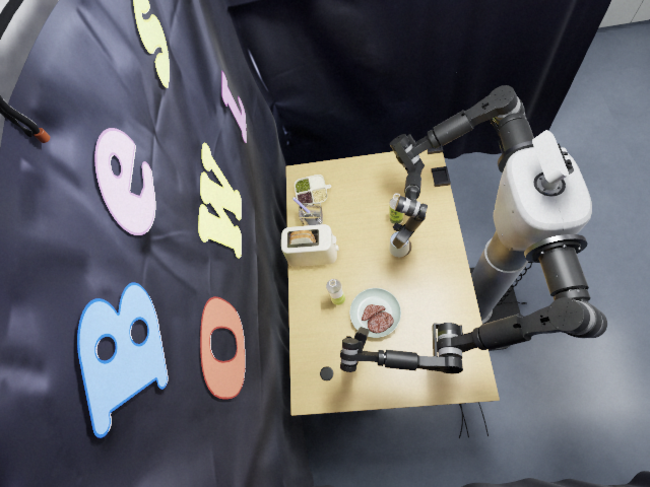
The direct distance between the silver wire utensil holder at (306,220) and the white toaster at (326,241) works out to 29 centimetres.
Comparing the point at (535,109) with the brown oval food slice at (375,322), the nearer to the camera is the brown oval food slice at (375,322).
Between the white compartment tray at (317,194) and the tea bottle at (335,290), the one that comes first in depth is the tea bottle.
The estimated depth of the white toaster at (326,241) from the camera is 177 centimetres.
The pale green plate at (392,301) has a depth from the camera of 178 centimetres.
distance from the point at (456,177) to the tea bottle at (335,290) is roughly 164 centimetres
